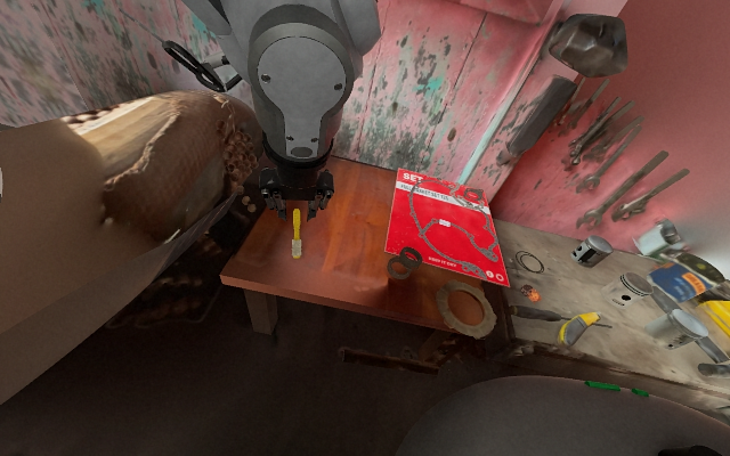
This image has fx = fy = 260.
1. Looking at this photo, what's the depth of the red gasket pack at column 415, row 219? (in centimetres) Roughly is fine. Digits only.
55
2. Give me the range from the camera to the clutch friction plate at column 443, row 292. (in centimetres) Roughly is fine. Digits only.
43
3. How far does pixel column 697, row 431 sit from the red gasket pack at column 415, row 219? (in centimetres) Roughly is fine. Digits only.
44
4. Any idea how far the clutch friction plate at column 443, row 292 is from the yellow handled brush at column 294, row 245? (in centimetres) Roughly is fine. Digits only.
25
